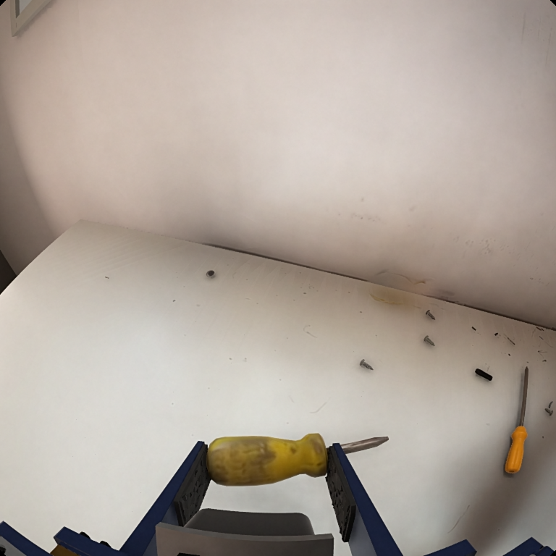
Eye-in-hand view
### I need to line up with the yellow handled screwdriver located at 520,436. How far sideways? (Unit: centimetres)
Close to 23.9 cm to the right.

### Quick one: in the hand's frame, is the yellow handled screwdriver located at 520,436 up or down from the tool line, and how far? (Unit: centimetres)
4.8 cm down in the wrist view.

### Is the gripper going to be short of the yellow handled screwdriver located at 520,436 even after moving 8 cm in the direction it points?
No.

